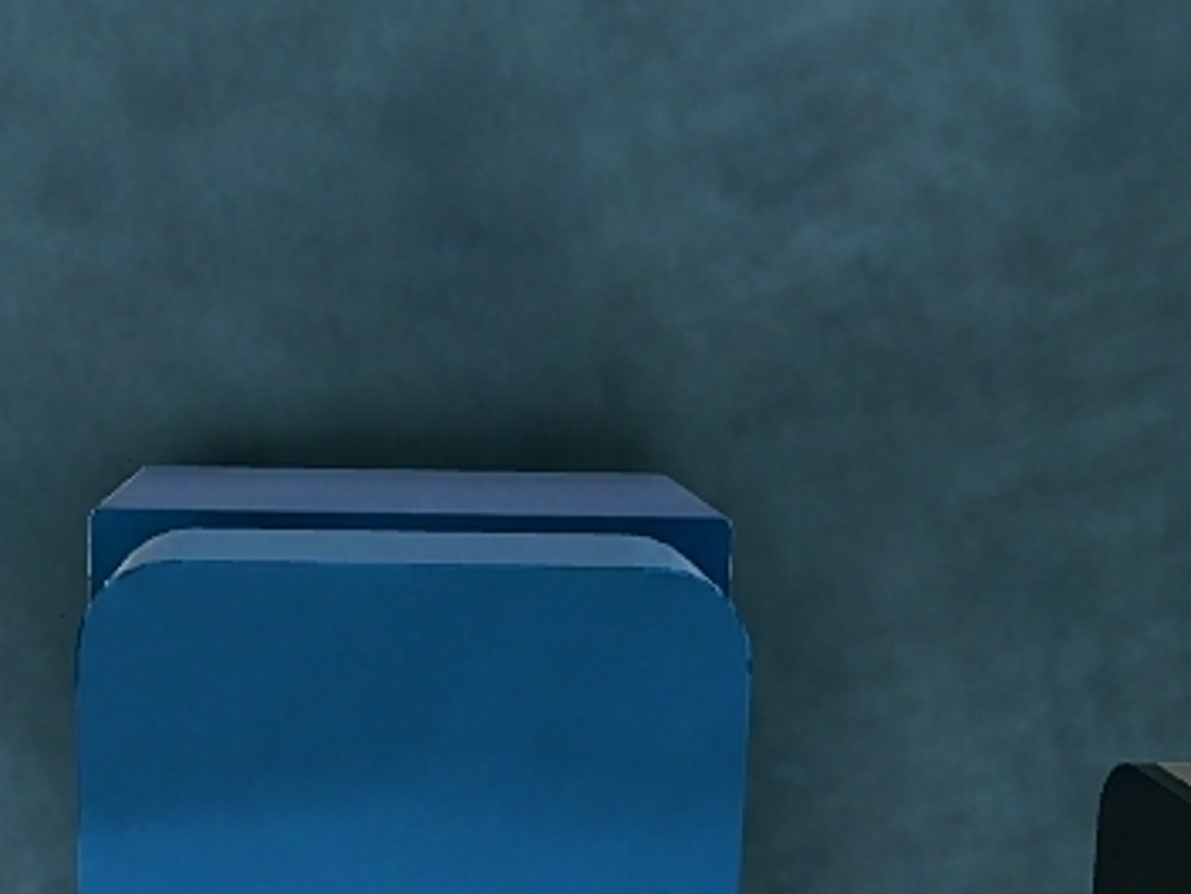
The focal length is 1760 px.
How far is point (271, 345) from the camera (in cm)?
20.4
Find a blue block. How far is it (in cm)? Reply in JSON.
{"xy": [497, 679], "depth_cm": 15.3}
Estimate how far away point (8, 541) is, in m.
0.207
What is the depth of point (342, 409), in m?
0.205
